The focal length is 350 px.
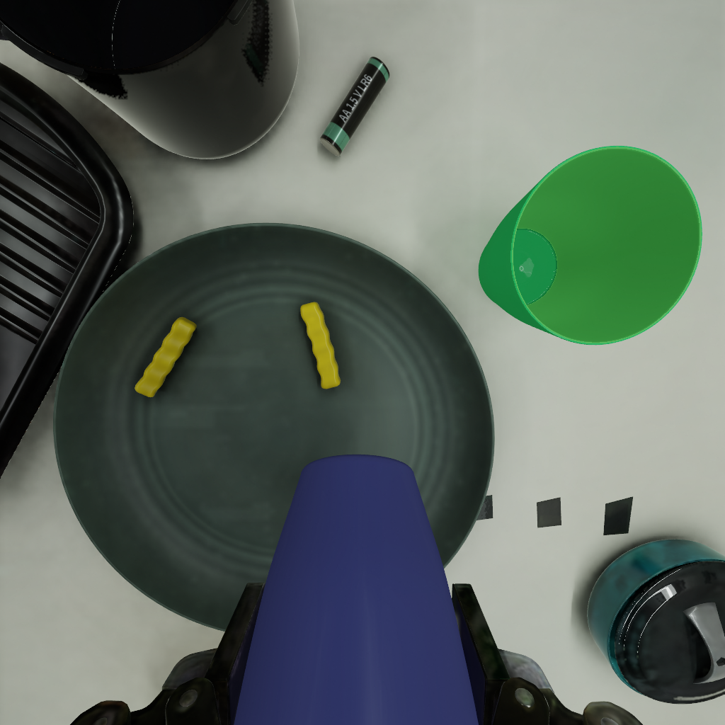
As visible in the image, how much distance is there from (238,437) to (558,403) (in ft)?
0.71

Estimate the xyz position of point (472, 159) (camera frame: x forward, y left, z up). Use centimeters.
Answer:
(20.7, -6.6, 12.2)

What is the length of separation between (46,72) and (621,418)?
1.352ft

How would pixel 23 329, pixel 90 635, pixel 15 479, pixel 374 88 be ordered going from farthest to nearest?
pixel 90 635
pixel 15 479
pixel 23 329
pixel 374 88

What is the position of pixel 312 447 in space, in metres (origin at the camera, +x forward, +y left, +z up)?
(0.228, 0.033, -0.056)

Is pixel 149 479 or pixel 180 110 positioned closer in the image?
pixel 180 110

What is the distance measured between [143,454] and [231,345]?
95mm

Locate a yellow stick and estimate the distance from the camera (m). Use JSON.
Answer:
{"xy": [156, 372], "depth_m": 0.205}

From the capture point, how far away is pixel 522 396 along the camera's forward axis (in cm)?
23.3

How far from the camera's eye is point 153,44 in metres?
0.19

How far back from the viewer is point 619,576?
23.9 centimetres

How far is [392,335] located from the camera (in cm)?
21.5

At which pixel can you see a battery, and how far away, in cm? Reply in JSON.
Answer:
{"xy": [345, 128], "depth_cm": 19.0}

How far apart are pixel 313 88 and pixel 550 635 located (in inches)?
16.23

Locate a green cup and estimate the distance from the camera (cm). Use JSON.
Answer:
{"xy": [626, 223], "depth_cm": 16.7}

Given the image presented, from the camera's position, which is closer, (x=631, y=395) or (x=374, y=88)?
(x=374, y=88)

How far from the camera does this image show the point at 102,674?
26.6cm

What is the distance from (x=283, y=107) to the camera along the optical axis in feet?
0.62

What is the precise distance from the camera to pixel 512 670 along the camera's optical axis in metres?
0.10

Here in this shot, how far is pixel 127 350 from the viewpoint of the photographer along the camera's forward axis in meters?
0.21
